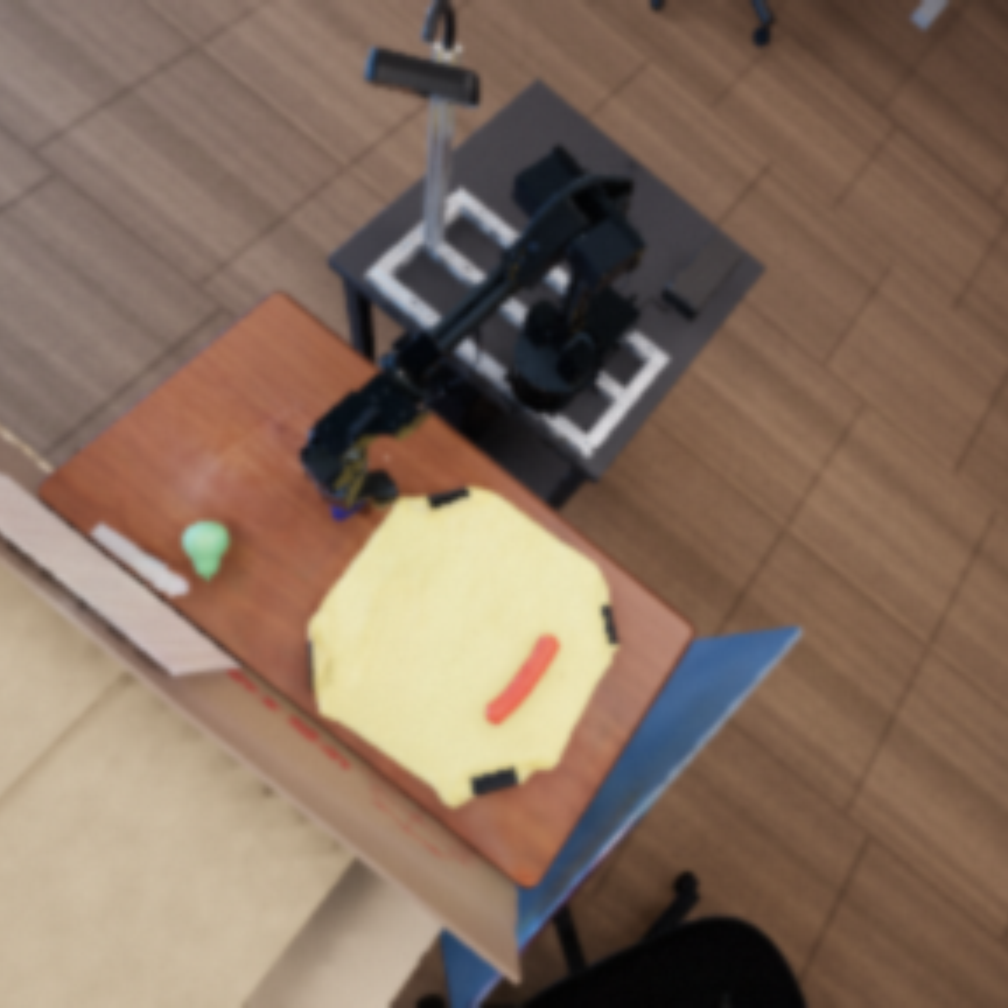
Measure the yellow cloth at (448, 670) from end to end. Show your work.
True size: about 29.4 cm
Edges: (385, 755), (549, 535)
Size in pixels = sqrt((549 - 385)^2 + (755 - 535)^2) = 274 px
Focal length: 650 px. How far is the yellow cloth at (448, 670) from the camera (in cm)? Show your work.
Depth = focal length * true size / size in pixels = 650 * 29.4 / 274 = 69.7 cm
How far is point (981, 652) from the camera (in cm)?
177.9
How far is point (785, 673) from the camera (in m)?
1.64
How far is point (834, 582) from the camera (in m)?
1.73
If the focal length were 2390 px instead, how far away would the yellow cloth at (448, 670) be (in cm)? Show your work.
Depth = focal length * true size / size in pixels = 2390 * 29.4 / 274 = 256.4 cm
